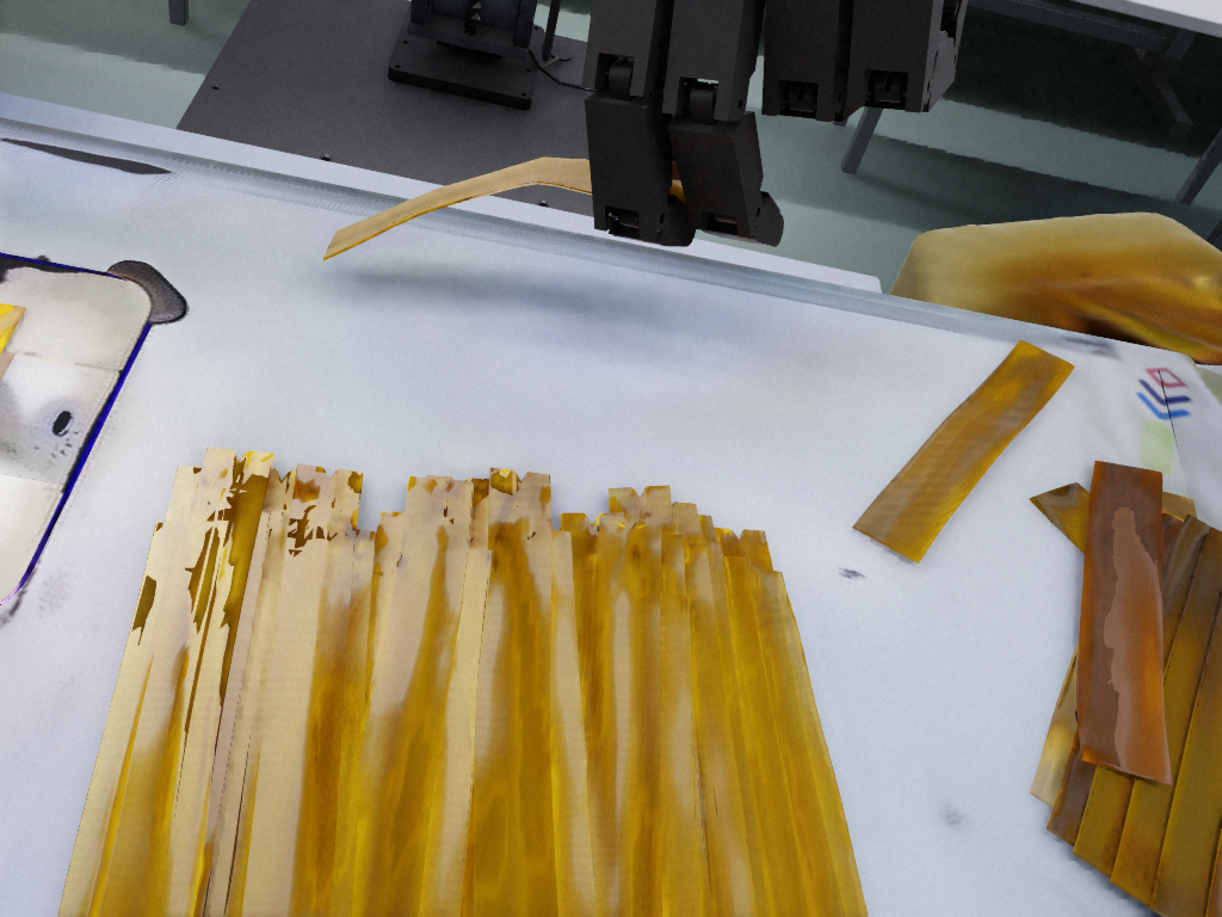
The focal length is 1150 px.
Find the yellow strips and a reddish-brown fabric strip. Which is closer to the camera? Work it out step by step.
Yellow strips: pixel (312, 663), depth ≈ 39.0 cm
Reddish-brown fabric strip: pixel (1130, 725), depth ≈ 44.8 cm
Compare the depths: 39.0 < 44.8
Closer: yellow strips
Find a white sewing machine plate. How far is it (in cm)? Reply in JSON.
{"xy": [68, 405], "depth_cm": 45.3}
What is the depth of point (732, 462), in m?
0.52
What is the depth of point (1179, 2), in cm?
200.0
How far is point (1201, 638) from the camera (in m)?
0.49
